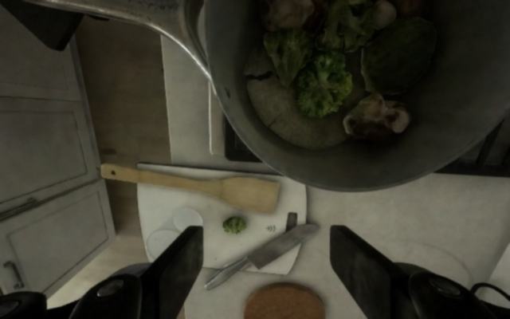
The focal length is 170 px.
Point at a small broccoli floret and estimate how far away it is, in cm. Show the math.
Position in the image: (237, 223)
Endpoints: (225, 231), (243, 219)
Size in pixels = sqrt((243 - 225)^2 + (231 - 219)^2) = 22 px
True size: about 3.6 cm
Depth = focal length * true size / size in pixels = 170 * 3.6 / 22 = 27.8 cm
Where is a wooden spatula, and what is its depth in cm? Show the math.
Position in the image: (260, 199)
Endpoints: (101, 168), (277, 198)
Size in pixels = sqrt((277 - 101)^2 + (198 - 168)^2) = 179 px
True size: about 29.9 cm
Depth = focal length * true size / size in pixels = 170 * 29.9 / 179 = 28.4 cm
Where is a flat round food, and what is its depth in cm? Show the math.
Position in the image: (300, 127)
Endpoints: (281, 114), (309, 136)
Size in pixels = sqrt((309 - 281)^2 + (136 - 114)^2) = 36 px
True size: about 4.6 cm
Depth = focal length * true size / size in pixels = 170 * 4.6 / 36 = 21.7 cm
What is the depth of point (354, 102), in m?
0.200
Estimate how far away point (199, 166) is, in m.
0.289
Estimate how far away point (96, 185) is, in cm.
113.6
